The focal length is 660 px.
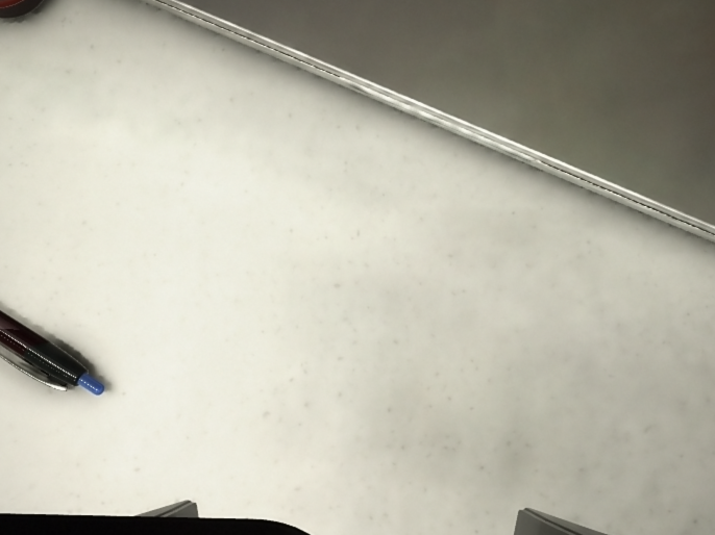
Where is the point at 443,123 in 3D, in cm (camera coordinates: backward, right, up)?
(-28.7, 3.7, 6.3)

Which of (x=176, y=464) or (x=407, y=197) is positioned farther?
(x=407, y=197)

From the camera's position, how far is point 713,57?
0.290m

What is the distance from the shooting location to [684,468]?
268 millimetres

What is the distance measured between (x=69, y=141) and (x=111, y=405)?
118mm

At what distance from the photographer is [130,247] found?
0.927ft

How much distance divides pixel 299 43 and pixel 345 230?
8.3cm

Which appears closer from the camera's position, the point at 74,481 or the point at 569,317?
the point at 74,481

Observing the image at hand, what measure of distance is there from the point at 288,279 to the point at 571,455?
137 mm

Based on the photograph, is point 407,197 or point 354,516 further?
point 407,197

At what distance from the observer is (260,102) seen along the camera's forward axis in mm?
301

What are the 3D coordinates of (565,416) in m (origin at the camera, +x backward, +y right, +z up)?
(-0.271, 0.085, -0.061)

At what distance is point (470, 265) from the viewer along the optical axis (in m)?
0.285

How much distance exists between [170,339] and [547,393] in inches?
6.20

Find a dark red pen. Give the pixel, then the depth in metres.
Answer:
(2, 327), 0.262 metres

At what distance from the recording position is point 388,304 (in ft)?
0.919

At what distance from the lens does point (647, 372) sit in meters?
0.277

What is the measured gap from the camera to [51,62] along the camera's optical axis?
30.2cm
